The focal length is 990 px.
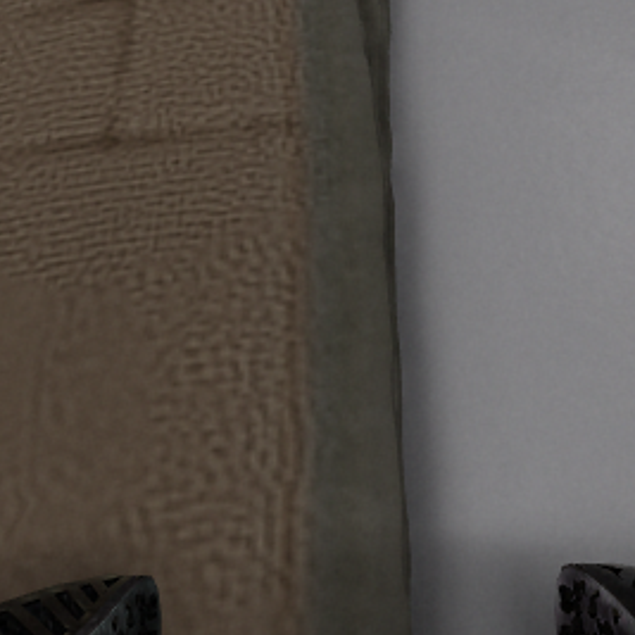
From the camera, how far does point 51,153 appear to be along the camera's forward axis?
153mm

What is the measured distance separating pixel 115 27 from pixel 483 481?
3.91 inches

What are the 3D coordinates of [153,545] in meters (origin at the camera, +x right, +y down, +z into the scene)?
(-0.019, 0.025, 0.117)

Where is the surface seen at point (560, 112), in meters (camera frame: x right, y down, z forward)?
(0.038, -0.032, 0.149)

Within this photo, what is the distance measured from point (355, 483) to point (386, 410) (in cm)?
1.0

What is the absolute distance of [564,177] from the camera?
143 mm

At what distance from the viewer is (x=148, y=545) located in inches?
4.60

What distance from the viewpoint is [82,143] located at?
153mm

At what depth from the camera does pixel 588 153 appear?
0.474 feet

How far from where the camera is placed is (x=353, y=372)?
125mm

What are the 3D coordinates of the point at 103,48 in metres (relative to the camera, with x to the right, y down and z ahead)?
(-0.036, -0.046, 0.164)

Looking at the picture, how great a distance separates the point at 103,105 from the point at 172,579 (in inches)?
3.06

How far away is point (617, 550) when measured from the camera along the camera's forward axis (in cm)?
11.6

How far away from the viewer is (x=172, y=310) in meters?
0.133

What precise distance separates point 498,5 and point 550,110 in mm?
26

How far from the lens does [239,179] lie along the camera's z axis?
0.470 feet
